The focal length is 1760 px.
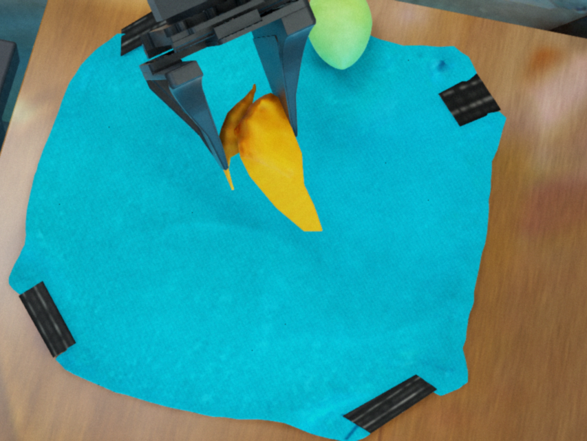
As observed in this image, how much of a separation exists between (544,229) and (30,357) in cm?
36.6

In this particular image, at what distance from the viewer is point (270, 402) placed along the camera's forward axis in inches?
45.77

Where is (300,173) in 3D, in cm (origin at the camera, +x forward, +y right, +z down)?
(114.2, 0.4, -3.0)

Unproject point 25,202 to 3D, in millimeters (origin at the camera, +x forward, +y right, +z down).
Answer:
(1221, -186, -13)

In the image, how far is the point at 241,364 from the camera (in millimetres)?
1175

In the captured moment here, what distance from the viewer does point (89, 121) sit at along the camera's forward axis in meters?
1.25

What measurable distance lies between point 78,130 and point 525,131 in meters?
0.32

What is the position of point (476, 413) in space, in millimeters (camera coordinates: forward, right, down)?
(1170, 122, 129)

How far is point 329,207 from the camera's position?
122.6 cm

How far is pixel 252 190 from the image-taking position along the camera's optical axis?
1228mm

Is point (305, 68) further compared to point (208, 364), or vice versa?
point (305, 68)

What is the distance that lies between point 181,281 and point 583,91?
1.071 feet

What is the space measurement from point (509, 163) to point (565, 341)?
138mm

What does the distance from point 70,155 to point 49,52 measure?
0.09 m

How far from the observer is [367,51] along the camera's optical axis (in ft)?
4.20

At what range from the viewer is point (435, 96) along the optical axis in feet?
4.16

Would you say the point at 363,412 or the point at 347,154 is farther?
the point at 347,154

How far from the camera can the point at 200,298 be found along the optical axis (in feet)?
3.92

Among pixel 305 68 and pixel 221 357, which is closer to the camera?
pixel 221 357

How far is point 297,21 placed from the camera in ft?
3.47

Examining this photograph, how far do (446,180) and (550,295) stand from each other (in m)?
0.11
